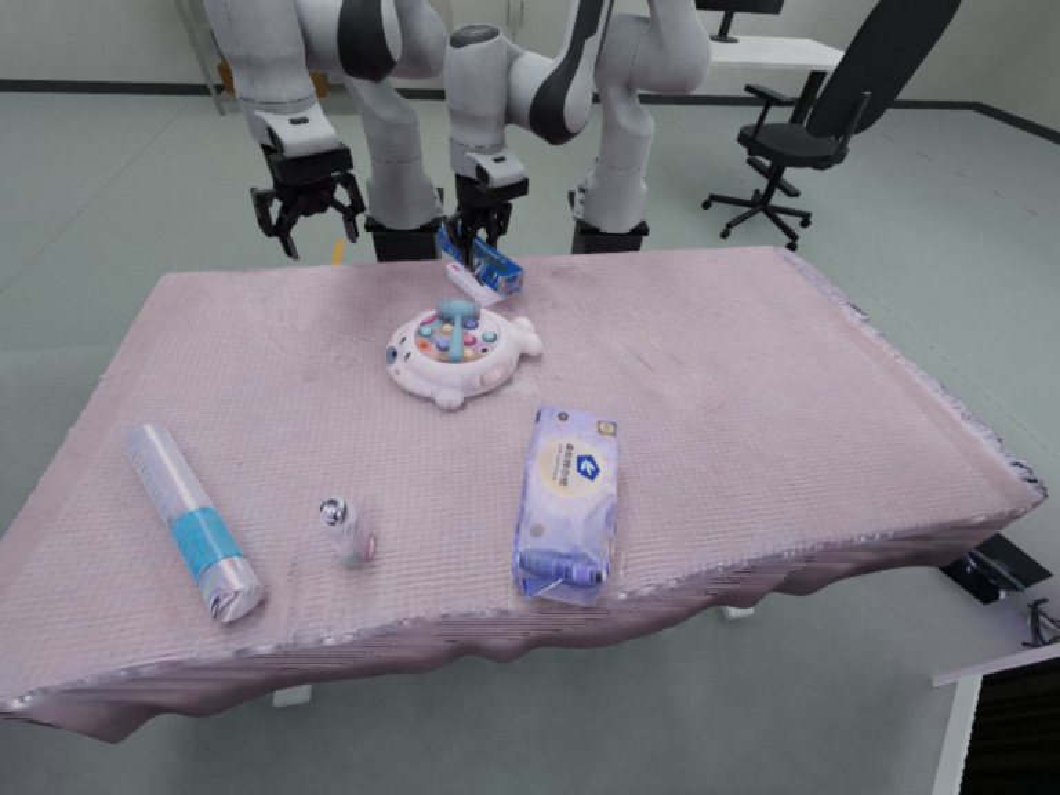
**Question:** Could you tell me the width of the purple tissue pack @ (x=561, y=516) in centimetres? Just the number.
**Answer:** 10.8

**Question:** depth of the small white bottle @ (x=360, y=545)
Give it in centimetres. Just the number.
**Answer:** 49.4

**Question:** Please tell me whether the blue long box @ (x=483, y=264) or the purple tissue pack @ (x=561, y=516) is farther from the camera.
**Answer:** blue long box

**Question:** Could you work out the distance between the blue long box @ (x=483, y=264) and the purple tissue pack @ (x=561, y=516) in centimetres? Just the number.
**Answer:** 51.2

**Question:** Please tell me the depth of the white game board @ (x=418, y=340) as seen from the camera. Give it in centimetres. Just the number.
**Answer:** 70.7

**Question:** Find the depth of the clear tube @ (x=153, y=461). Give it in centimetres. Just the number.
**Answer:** 53.6

